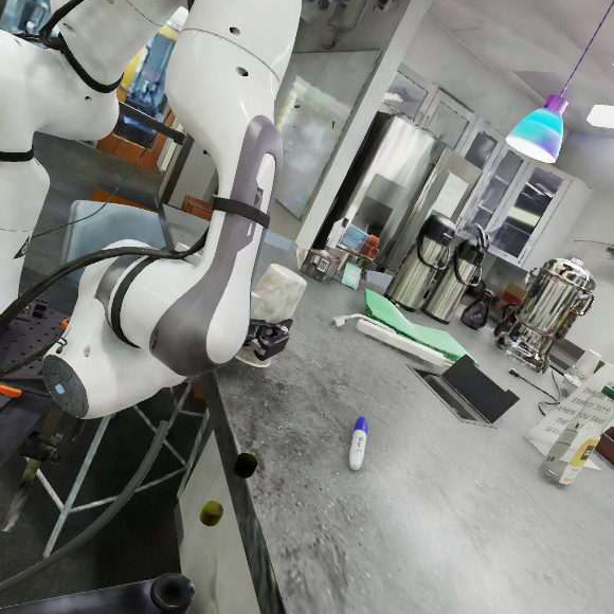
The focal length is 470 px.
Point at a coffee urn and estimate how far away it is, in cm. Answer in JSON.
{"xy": [540, 311], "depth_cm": 187.2}
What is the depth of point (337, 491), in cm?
58.9
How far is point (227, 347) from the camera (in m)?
0.439
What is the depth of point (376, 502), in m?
0.607
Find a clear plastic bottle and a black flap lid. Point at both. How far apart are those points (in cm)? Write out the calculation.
Clear plastic bottle: at (573, 438), depth ≈ 90.3 cm
Black flap lid: at (458, 372), depth ≈ 122.5 cm
Difference across the image ≈ 15.1 cm
Depth difference = 122.5 - 90.3 = 32.2 cm
Straight-line distance = √(difference across the image² + depth difference²) = √(15.1² + 32.2²) = 35.6 cm
